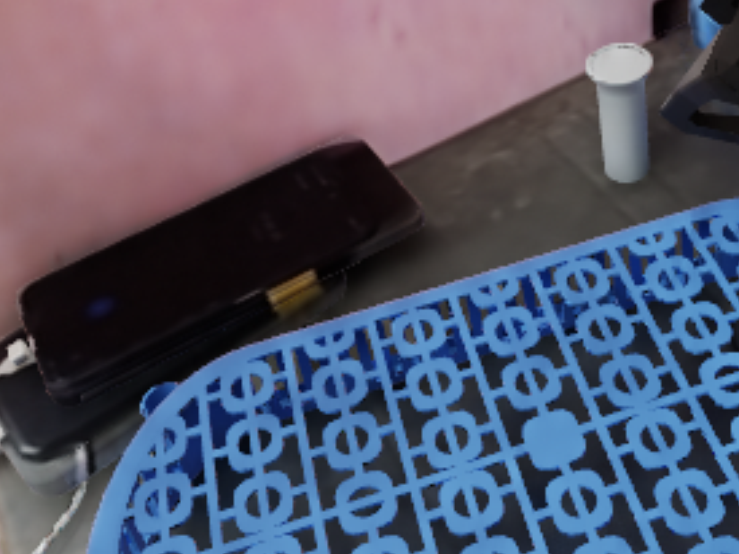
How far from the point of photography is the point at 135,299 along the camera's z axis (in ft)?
1.680

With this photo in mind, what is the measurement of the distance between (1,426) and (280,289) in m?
0.124

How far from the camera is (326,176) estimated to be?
544 millimetres

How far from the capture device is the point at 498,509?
0.357 m

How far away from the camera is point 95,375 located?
0.486m

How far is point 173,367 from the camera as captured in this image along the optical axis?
1.612 ft

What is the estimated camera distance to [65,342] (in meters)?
0.503

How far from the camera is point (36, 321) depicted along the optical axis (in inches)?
20.33

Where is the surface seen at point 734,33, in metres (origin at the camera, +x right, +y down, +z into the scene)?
(0.114, -0.076, 0.330)

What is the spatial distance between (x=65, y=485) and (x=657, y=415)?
0.793 feet

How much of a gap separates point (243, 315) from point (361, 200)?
0.256 ft

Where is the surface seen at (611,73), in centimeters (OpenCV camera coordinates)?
(11.0, -9.2, 48.9)

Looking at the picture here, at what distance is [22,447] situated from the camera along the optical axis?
1.572ft
